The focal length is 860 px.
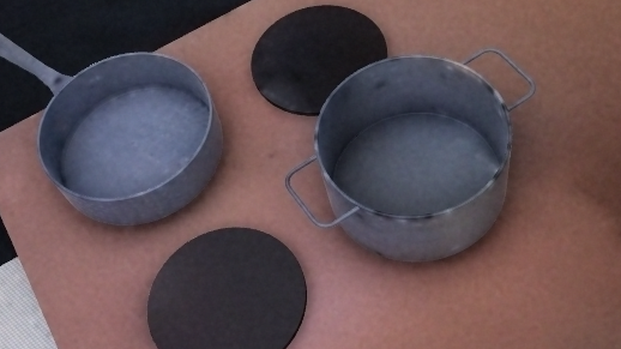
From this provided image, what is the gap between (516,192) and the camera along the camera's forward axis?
543 millimetres

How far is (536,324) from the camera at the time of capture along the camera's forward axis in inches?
19.54

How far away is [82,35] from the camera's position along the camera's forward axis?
0.732m

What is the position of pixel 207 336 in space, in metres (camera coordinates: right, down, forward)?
(-0.061, 0.097, 0.520)

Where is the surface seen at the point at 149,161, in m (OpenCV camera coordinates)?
(-0.110, -0.009, 0.593)

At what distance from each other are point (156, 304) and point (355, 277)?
124 millimetres

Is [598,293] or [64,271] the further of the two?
[64,271]

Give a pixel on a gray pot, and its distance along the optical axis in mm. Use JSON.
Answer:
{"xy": [377, 155], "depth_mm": 566}

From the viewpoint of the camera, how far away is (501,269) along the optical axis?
518 mm

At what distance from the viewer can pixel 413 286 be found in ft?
1.709

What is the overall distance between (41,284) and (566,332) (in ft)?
1.078

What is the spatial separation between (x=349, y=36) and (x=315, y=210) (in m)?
0.144

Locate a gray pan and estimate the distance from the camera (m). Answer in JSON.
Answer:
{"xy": [100, 149], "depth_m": 0.604}

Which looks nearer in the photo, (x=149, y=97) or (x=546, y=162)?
(x=546, y=162)

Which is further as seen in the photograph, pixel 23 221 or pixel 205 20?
pixel 205 20

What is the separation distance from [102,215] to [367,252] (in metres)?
0.172

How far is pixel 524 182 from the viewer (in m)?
0.546

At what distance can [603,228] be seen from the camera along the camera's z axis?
52.1 cm

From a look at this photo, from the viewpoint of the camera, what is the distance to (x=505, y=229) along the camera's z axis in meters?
0.531
